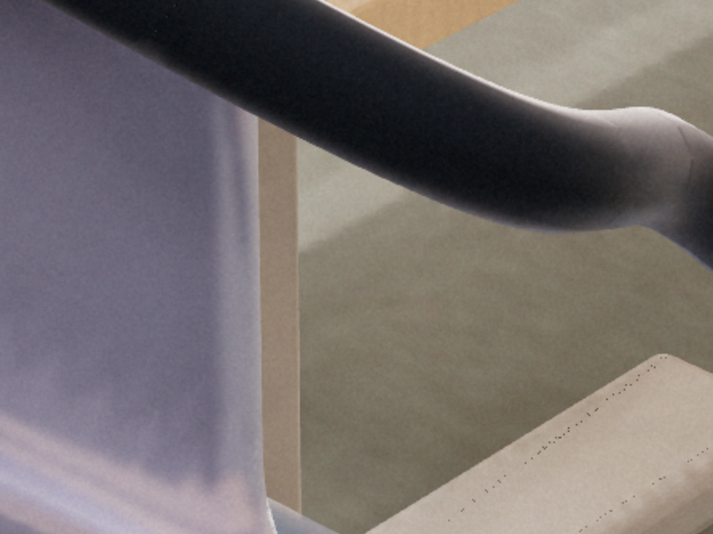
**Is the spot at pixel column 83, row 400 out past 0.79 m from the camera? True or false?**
False

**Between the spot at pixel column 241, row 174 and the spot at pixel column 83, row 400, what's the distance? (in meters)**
~0.036 m

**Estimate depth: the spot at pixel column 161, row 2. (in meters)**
~0.507 m

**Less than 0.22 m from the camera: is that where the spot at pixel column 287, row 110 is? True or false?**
False

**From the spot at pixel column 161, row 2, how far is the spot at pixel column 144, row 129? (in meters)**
~0.056 m

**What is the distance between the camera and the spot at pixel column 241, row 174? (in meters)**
~0.583 m

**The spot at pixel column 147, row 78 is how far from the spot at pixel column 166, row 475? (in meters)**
~0.056 m

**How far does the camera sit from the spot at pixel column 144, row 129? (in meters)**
~0.562 m

